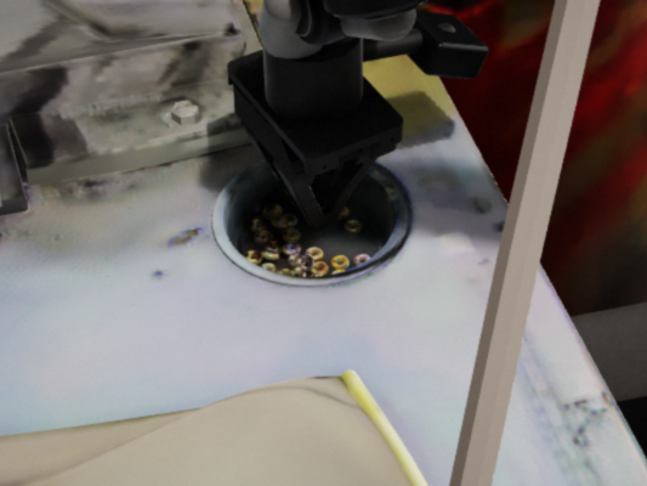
1. If I drew a straight line from the spot at <467, 241> to the spot at <158, 407>, how long would it be in cm?
Somewhere around 22 cm.
2. Give the 3D distance separating the spot at <10, 116> and the spot at <287, 406>. Use cm.
Somewhere around 32 cm.
3. How far is the spot at <149, 368> from where the picture was taken in cm?
I'd say 119 cm.
4. How far into the scene is the spot at <287, 406>, counting from the camera in cm?
It's 111 cm away.
5. Find the depth of the spot at <56, 126>. Use cm.
The camera is 132 cm from the spot at <56, 126>.
6. Say how far the spot at <56, 126> is from the spot at <149, 368>. Use cm.
It comes to 20 cm.
7. Where along the depth axis is the spot at <467, 241>, counting from the camera in cm?
Maybe 126 cm.
